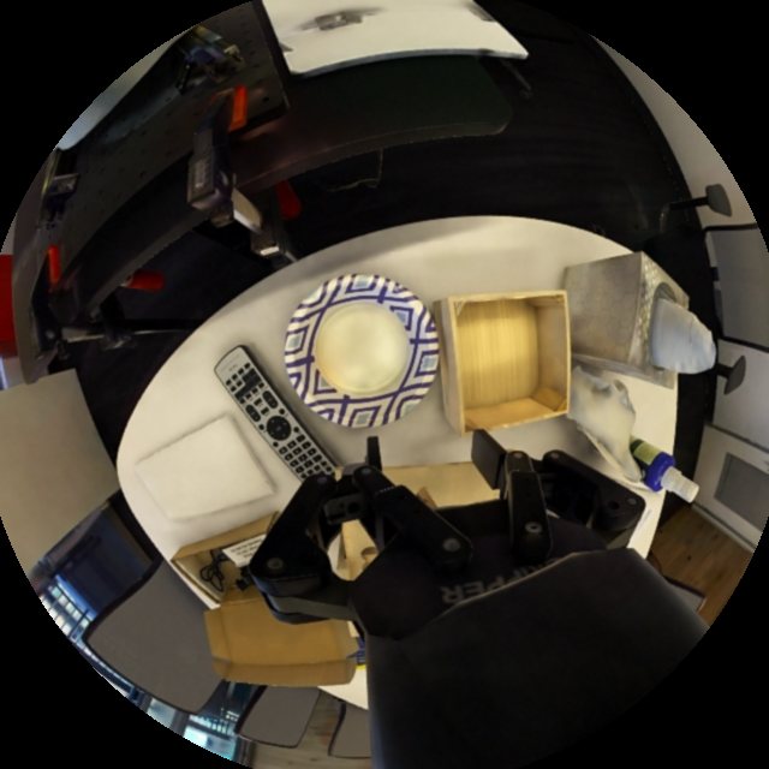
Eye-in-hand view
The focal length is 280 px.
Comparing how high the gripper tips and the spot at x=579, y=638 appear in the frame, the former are higher.
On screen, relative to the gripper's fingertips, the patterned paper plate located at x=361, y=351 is higher.
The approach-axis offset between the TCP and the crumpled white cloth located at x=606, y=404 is 76 millimetres.
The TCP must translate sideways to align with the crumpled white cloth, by 244 millimetres to the right.
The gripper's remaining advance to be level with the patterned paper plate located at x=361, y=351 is 143 millimetres.
